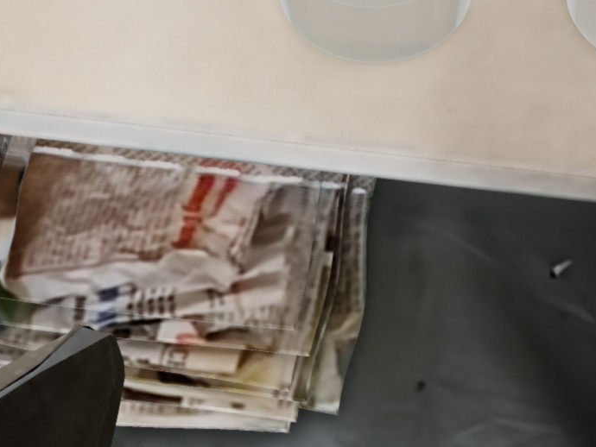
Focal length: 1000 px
Query: Could you tell me how far apart the spot at pixel (503, 47) and the spot at pixel (155, 169) really are? Answer in inches. Roughly is fine. Digits only.
Result: 12
Query: In this image, is the spot at pixel (15, 267) over 10 inches away from the camera? True or false?
Result: true
Query: For the spot at pixel (237, 382) and the spot at pixel (101, 346), whose distance to the camera is larger?
Result: spot at pixel (237, 382)
